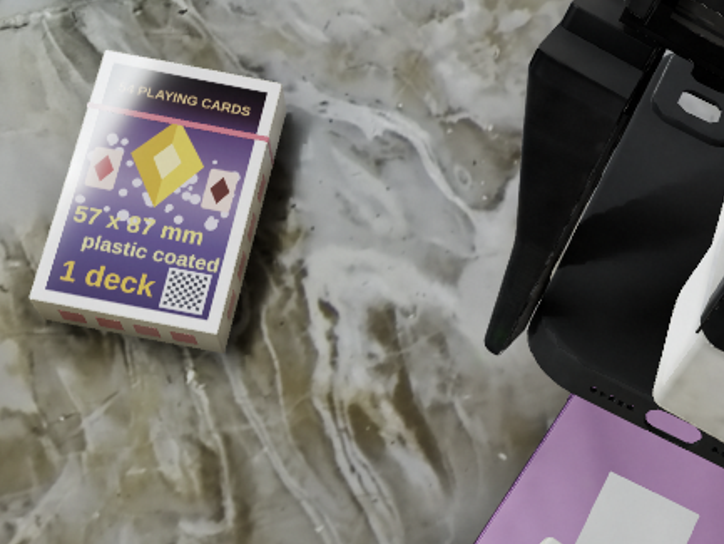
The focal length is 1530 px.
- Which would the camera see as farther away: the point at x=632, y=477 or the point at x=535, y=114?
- The point at x=632, y=477.
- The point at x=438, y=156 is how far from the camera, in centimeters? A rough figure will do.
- 53 cm.
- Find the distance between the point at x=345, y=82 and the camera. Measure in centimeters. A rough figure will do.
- 54 cm.
